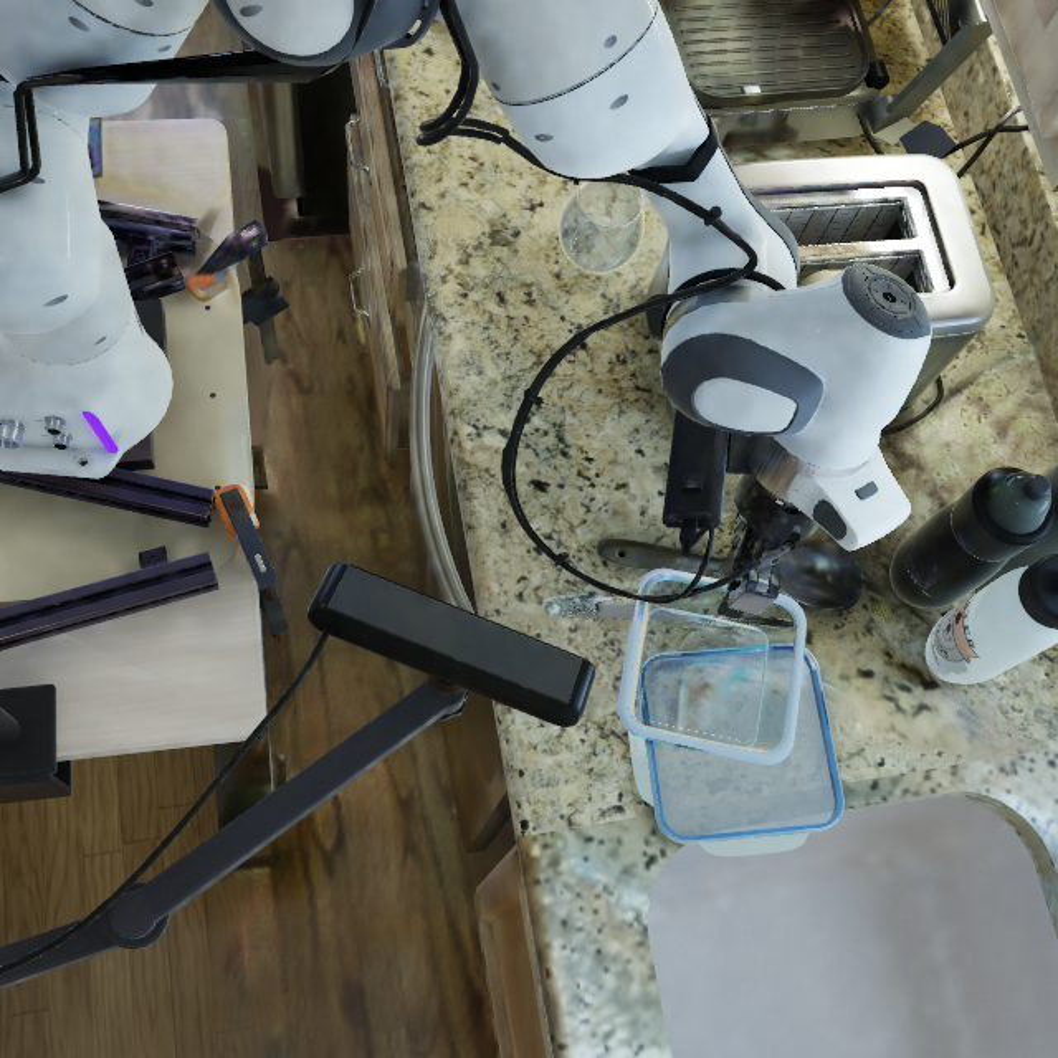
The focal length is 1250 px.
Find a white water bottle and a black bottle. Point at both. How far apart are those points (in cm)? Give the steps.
White water bottle: at (987, 619), depth ≈ 105.1 cm
Black bottle: at (957, 557), depth ≈ 108.5 cm
Difference across the image ≈ 5.2 cm
Depth difference = 108.5 - 105.1 = 3.4 cm
Straight-line distance = √(difference across the image² + depth difference²) = √(5.2² + 3.4²) = 6.2 cm
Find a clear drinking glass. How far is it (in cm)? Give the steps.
Pixel: (600, 217)
Edge pixels: (558, 228), (644, 228)
Size in pixels = 644 - 558 = 86 px
Physical size ≈ 8.5 cm
Depth = focal length · physical size / size in pixels = 1250 · 8.5 / 86 = 123.5 cm
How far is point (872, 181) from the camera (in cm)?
113.6
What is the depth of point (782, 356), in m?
0.848
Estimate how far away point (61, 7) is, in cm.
70.6
